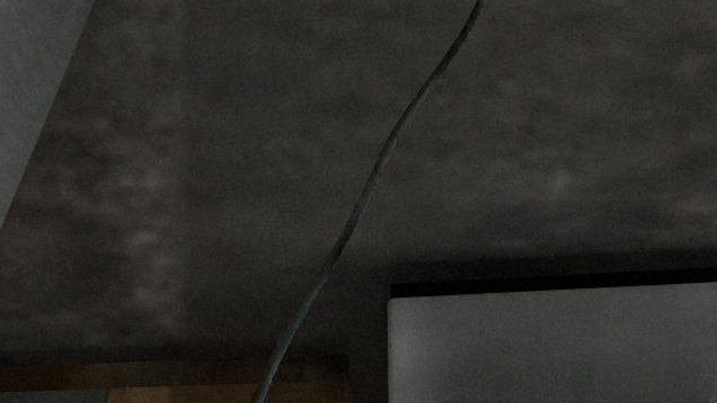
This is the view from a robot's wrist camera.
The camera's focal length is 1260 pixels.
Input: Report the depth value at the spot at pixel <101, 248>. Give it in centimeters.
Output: 189.8 centimeters or so.
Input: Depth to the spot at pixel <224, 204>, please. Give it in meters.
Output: I'd estimate 1.847 meters.
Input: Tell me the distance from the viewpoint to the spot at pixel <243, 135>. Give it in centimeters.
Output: 177.2 centimeters or so.
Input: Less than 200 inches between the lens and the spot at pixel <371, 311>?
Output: yes
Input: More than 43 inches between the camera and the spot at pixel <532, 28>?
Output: yes
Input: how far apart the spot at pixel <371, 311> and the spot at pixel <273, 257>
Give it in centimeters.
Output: Close to 18.5 centimeters.
